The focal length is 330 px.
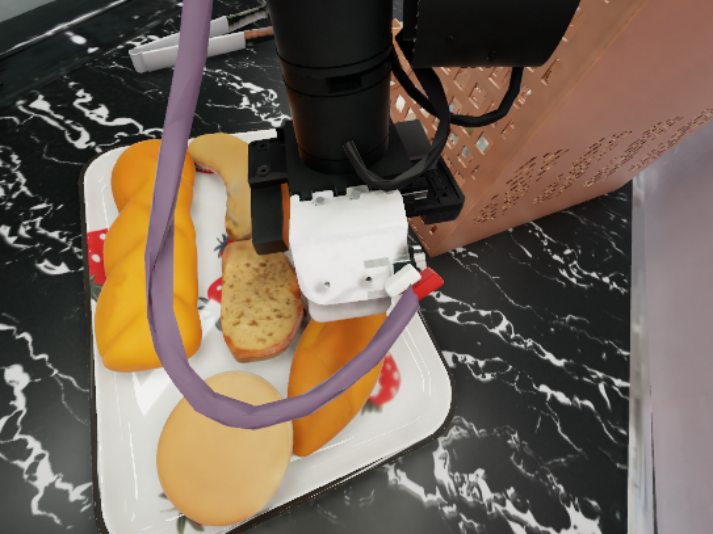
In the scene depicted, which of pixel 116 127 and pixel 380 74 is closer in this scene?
pixel 380 74

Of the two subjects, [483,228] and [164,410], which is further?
[483,228]

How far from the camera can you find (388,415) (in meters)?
0.273

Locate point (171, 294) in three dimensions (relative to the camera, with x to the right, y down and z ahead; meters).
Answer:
(-0.052, 0.008, 0.089)

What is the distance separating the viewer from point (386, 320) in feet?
0.403

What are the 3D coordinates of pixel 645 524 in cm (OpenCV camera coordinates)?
(23.8, 21.2, 30.0)

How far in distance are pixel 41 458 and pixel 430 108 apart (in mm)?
331

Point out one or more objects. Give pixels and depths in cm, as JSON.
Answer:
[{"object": "bread slice", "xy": [271, 290], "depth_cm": 27.9}]

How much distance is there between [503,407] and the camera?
304 millimetres

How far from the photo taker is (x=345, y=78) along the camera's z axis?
0.158 metres

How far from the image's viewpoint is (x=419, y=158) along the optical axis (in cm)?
22.7

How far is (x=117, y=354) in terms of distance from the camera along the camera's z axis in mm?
217

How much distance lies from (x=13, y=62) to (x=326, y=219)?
499 mm

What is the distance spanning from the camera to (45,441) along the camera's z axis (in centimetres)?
21.6

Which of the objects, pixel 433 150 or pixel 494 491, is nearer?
pixel 433 150

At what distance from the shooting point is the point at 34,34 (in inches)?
15.27

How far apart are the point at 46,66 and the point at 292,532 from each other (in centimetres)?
56.2

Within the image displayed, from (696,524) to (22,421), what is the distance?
50.3 centimetres
